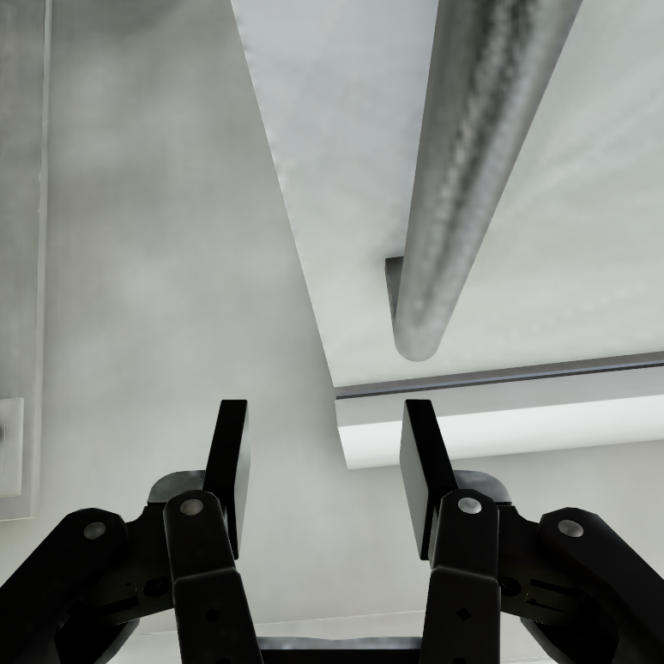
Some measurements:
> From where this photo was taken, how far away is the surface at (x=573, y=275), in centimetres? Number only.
26.5
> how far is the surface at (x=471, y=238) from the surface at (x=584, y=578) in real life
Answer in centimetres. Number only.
6.6
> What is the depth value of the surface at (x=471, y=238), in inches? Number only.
5.0
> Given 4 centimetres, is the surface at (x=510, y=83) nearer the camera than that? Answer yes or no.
no
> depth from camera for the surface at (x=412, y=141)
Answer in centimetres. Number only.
15.7
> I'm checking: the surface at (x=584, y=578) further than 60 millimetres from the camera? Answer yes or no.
yes
